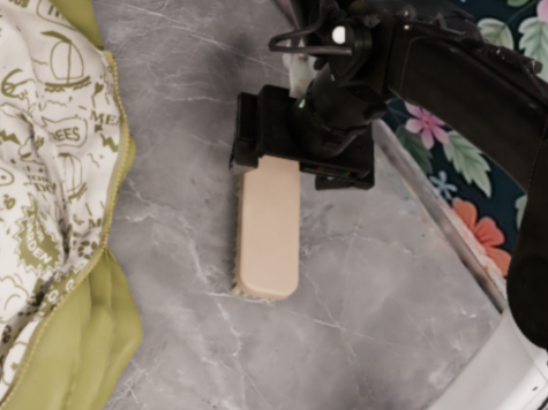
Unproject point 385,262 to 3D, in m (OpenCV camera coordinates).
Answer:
(0.108, 0.055, 1.127)

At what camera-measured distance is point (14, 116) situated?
1.021 m

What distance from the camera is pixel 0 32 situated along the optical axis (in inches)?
40.64

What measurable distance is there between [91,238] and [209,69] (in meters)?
0.242

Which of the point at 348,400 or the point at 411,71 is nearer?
the point at 411,71

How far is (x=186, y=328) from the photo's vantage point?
1019 mm

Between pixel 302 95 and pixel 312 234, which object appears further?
pixel 312 234

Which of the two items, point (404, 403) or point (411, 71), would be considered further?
point (404, 403)

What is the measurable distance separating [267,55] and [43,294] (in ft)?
1.214

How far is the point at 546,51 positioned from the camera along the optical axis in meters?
1.056

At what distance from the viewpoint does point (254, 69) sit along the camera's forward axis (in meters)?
1.157

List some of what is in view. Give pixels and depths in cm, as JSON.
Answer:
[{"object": "brush", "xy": [261, 191], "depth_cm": 105.6}]

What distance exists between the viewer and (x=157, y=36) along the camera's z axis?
1.128 metres

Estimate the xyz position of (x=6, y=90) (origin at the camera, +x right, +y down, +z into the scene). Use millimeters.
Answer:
(-235, -101, 1024)

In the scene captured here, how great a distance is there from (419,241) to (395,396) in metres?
0.165

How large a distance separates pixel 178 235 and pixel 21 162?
154mm

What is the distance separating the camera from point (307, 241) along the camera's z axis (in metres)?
1.102

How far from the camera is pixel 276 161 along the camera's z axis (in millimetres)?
1075
